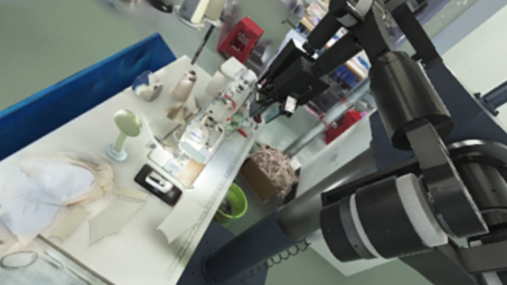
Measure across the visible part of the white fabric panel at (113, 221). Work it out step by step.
Actual size ≈ 7.1 cm
Endpoints: (104, 209), (119, 229)
Apparent size = √((119 − 104)² + (229 − 209)²) = 25 px
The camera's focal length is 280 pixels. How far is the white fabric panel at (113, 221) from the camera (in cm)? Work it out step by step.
Distance from the camera = focal length × actual size / apparent size = 280 × 7.1 / 25 = 79.5 cm
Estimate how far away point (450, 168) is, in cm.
26.7
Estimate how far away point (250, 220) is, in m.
2.103
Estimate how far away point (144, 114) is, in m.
1.039
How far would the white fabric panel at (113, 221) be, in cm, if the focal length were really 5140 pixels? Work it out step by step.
Distance from the camera = focal length × actual size / apparent size = 5140 × 7.1 / 25 = 1459.8 cm
